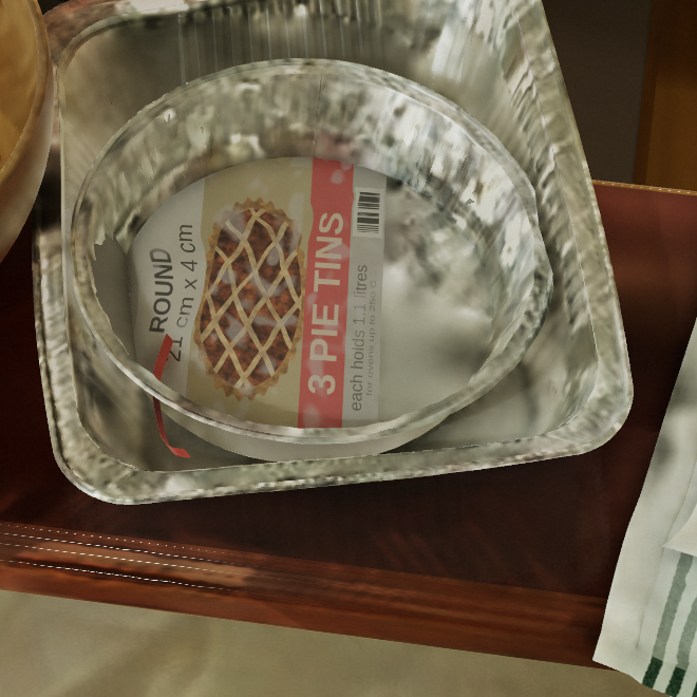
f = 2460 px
<question>How far does the camera sit from the spot at (661, 429)? Report lengths in millimeters.</question>
<answer>Around 1170 mm.</answer>
<question>How far does the camera sit from the spot at (581, 259)? Report lengths in millimeters.</question>
<answer>It's about 1157 mm away.</answer>
<question>What's the depth to the spot at (185, 599)? Report lengths in millimeters.</question>
<answer>The spot at (185, 599) sits about 1154 mm away.</answer>
<question>What depth would a depth sensor at the camera report for the spot at (311, 171)? Report lengths in millimeters.</question>
<answer>I'd estimate 1257 mm.</answer>
<question>How far is the spot at (185, 599) away from the spot at (614, 596)? Report lengths in millimeters.</question>
<answer>I get 201 mm.</answer>
